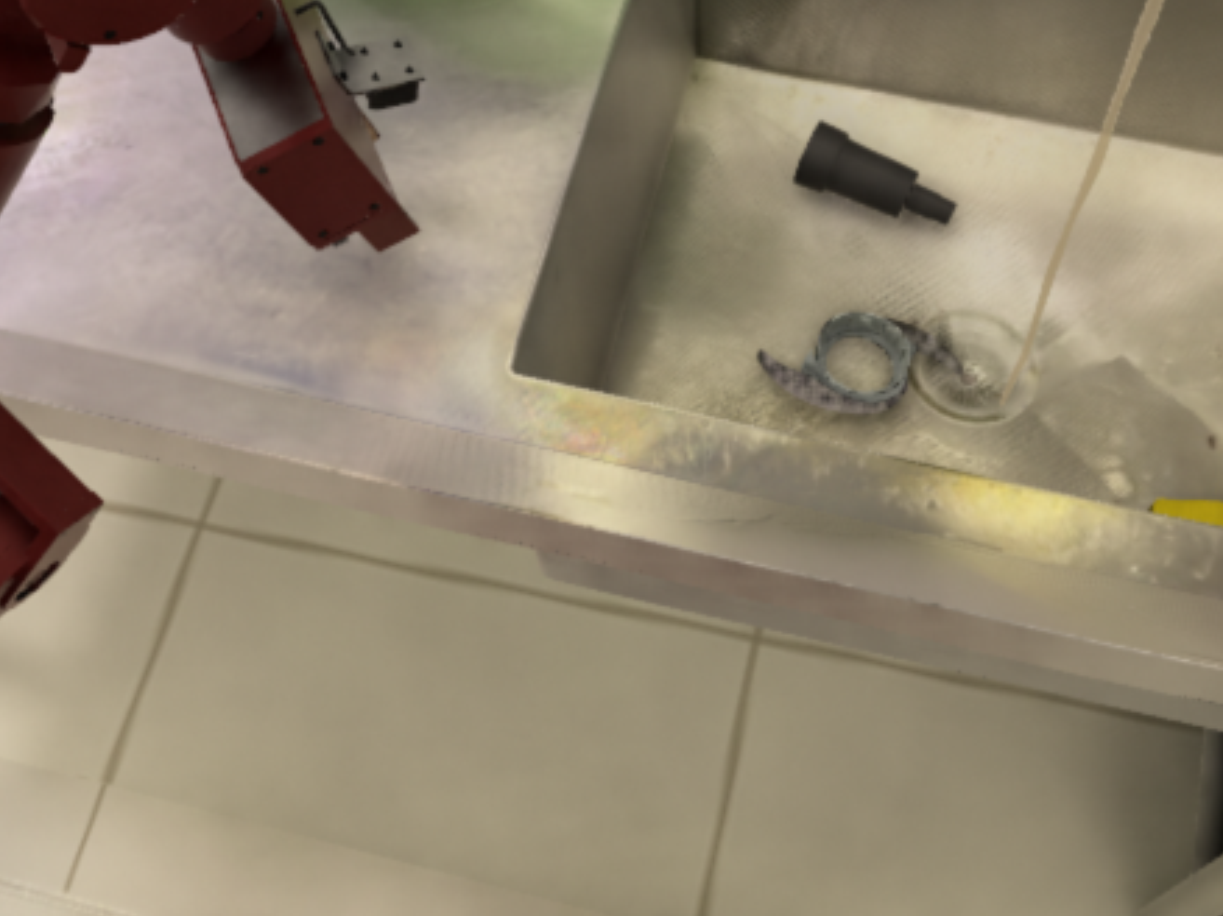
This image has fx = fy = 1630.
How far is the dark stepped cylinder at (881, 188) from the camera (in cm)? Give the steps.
True size ≈ 11.3 cm
Edges: (804, 150), (949, 222)
Size in pixels = sqrt((949 - 804)^2 + (222 - 150)^2) = 162 px
Distance = focal length * true size / size in pixels = 1630 * 11.3 / 162 = 113.7 cm
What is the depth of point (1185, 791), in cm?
158.4
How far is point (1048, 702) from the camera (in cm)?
162.8
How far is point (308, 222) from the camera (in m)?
0.699
